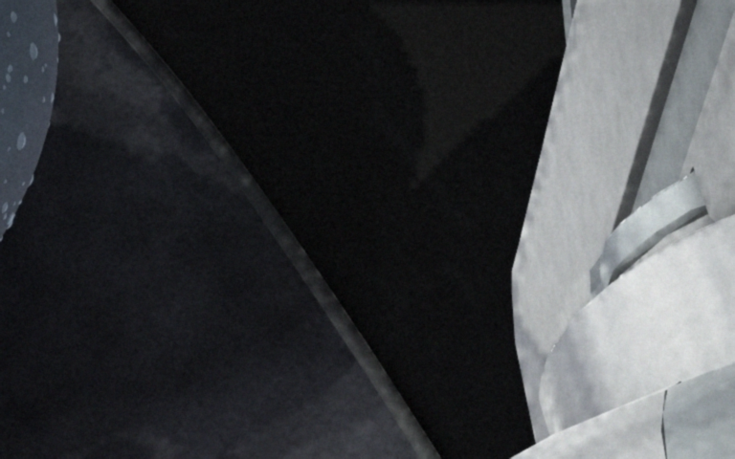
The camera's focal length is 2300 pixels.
In this picture, how far from the camera is pixel (556, 237)? It's roughly 44.7 centimeters from the lens.
Is pixel (297, 254) further away from the camera than pixel (35, 108)? Yep.
Estimate depth: pixel (255, 296). Its depth is about 56.7 centimeters.
Straight-line distance, pixel (368, 288) to pixel (297, 254)? Best guess: 2.0 centimeters.
how far is pixel (255, 296) from pixel (556, 237) in real life That's roughly 13.8 centimeters.
